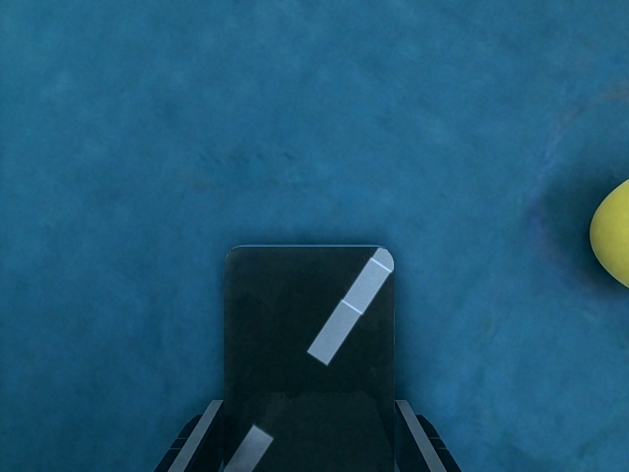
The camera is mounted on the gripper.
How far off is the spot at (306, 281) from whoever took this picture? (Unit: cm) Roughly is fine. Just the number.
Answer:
9
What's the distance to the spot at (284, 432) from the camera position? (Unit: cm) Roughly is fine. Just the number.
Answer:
9
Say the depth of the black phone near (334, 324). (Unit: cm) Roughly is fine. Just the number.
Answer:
9
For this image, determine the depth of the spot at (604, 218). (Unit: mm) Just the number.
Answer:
89
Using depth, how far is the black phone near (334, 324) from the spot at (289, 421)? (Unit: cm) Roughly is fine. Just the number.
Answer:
5
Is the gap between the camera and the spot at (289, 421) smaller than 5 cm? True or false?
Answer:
False.
